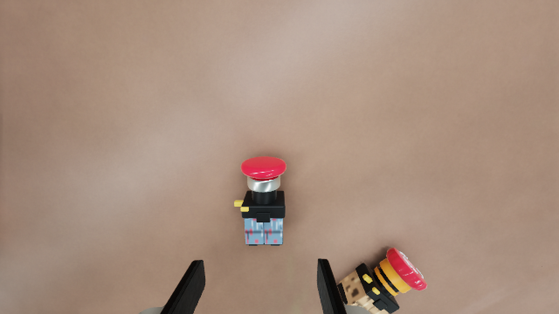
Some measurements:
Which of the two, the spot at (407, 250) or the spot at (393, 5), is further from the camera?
the spot at (407, 250)
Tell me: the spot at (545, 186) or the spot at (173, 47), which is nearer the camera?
the spot at (173, 47)
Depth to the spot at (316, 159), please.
approx. 173 mm
